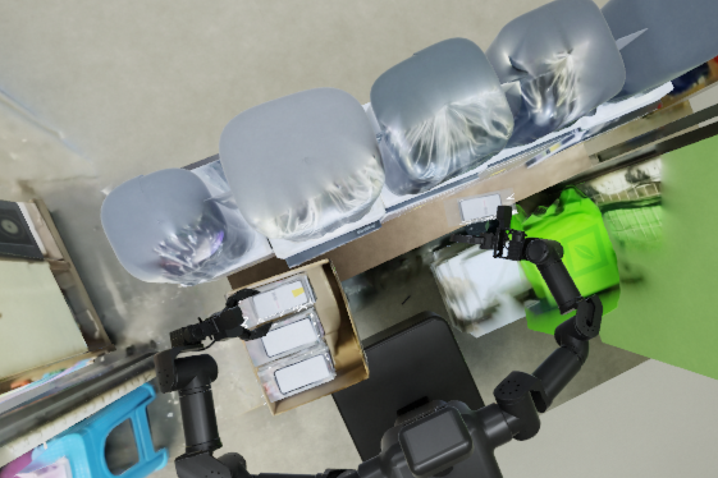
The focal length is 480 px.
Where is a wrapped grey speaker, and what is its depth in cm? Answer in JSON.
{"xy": [457, 92], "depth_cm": 98.8}
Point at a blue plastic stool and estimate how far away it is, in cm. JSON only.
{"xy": [86, 477], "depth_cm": 171.7}
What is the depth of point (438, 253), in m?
2.365
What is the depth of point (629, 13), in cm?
111.4
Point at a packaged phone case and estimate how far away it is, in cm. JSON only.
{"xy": [296, 375], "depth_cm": 145.1}
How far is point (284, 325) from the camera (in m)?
1.450
